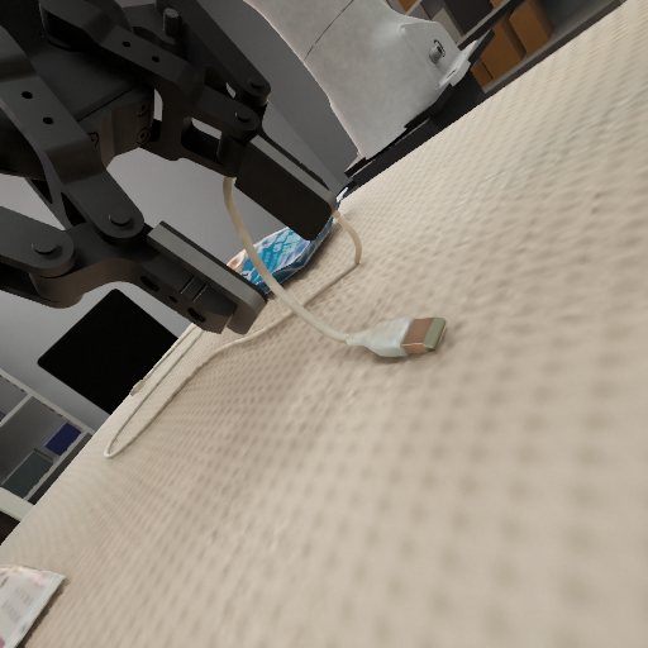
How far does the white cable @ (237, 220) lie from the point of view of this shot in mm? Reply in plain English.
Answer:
About 185 mm.
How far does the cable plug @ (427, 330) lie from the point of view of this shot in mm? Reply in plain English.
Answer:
About 134 mm.
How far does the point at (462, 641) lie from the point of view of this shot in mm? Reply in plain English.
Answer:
About 69 mm.
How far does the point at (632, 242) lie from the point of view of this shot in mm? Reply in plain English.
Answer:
About 105 mm.
